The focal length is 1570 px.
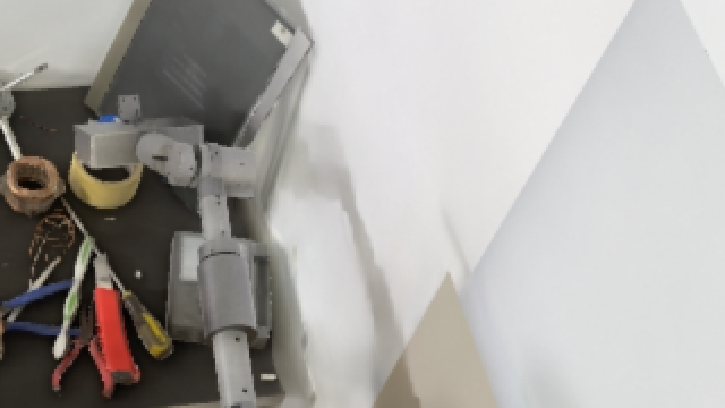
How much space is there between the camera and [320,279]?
6.976ft

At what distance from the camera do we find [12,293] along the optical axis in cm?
211.2

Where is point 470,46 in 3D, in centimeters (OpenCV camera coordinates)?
(11.4, -16.7, 165.5)

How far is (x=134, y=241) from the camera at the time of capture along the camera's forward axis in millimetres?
2211

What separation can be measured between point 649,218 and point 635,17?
17.6 cm

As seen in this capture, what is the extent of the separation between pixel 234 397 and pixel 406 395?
9.57 inches

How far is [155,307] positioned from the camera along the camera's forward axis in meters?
2.160

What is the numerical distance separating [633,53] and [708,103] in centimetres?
11.8

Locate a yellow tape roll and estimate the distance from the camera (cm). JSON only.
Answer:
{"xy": [105, 189], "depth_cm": 219.1}

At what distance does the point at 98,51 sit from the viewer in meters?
2.329

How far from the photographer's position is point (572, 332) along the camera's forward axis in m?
1.504

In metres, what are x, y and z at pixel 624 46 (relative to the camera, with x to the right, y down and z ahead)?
(0.231, -0.139, 1.377)

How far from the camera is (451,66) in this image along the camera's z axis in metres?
1.700

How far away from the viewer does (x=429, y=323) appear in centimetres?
180.5
